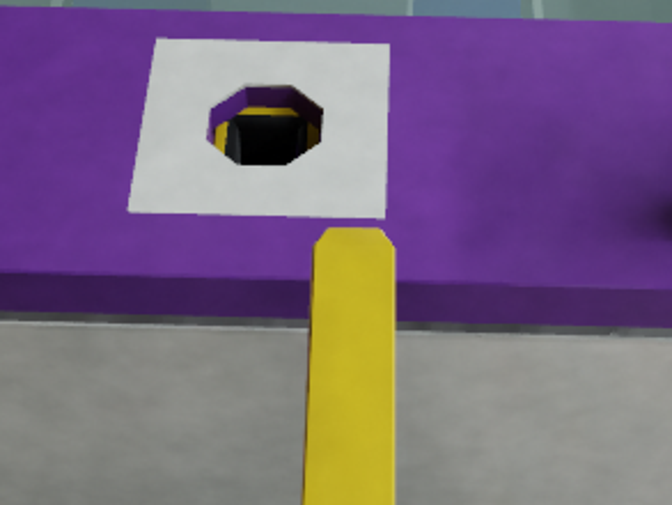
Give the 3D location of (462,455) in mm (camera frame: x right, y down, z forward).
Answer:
(17, 28, 220)

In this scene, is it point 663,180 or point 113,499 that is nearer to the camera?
point 663,180

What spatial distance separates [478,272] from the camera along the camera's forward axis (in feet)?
0.63

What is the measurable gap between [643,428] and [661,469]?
11 millimetres

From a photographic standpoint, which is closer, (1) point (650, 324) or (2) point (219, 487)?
(1) point (650, 324)

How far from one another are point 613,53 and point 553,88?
11 mm

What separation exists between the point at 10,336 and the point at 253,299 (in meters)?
0.03

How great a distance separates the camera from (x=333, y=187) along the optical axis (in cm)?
20.1

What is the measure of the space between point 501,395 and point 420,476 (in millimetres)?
22

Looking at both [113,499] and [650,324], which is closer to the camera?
[650,324]

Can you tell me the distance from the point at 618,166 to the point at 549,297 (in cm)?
2.2

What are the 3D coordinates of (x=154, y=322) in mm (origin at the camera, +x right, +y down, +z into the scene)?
(-23, 9, 200)

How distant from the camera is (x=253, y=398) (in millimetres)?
211

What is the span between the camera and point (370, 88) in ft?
0.70

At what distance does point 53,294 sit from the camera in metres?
0.20

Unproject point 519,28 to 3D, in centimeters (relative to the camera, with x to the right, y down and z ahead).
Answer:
(2.5, -3.1, 22.1)

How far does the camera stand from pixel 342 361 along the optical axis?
12.7 cm

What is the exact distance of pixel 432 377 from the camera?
0.676 ft

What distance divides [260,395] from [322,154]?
0.03 metres

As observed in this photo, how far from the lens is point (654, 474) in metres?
0.22

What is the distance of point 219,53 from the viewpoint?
218 mm
